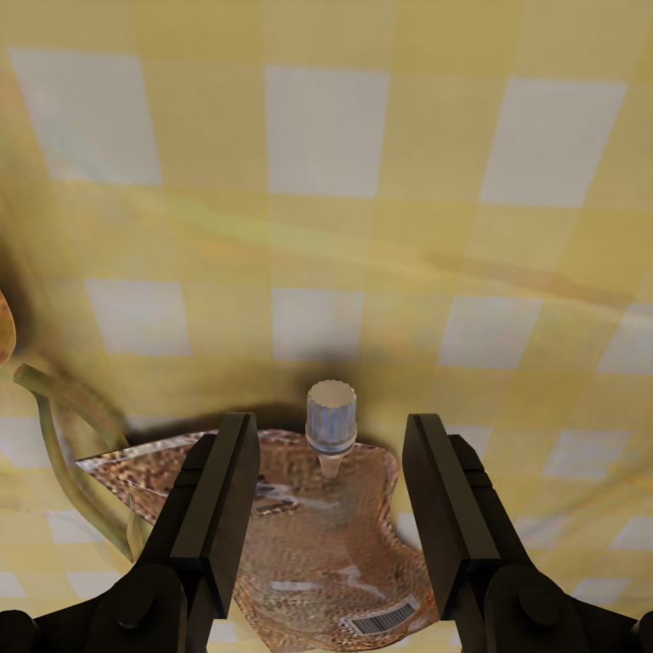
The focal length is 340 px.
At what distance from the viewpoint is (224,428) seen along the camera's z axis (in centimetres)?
8.2

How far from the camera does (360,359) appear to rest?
0.380 ft

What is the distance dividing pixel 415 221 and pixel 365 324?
0.113 ft

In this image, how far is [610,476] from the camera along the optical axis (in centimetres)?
14.4

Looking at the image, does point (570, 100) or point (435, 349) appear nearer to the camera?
point (570, 100)

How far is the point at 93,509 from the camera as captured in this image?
0.146 meters

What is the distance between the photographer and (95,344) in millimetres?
112

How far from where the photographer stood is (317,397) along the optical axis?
104 millimetres

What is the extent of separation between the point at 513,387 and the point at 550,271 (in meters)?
0.043

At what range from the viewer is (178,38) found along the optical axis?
74 mm

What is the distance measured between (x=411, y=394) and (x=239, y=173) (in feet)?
0.296

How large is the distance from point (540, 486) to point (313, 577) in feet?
0.356

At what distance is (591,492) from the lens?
149 millimetres

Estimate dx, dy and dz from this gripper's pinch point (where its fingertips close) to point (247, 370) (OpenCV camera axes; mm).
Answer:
(-29, -18, 28)

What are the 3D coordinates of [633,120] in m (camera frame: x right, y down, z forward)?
(0.074, -0.050, 0.082)

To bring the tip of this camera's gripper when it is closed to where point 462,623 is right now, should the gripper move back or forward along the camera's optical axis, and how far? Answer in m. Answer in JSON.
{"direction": "back", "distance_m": 0.030}

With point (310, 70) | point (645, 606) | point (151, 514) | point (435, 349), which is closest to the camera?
point (310, 70)

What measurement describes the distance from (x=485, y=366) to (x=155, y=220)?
112 millimetres

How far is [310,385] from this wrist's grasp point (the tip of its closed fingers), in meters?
0.034

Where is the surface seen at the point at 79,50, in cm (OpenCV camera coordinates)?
(-5.4, -6.1, 7.5)

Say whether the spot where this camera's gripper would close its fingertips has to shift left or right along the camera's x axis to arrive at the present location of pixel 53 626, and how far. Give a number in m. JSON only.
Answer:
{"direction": "left", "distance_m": 0.043}

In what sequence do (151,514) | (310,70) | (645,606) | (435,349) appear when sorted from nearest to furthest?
(310,70) < (435,349) < (151,514) < (645,606)

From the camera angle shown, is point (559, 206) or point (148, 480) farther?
point (148, 480)

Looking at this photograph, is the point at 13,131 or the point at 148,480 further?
the point at 148,480

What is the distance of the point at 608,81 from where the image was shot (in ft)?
0.257

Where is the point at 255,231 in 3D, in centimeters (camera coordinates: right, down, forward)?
(-2.0, -2.6, 9.4)

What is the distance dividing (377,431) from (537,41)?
4.76 inches
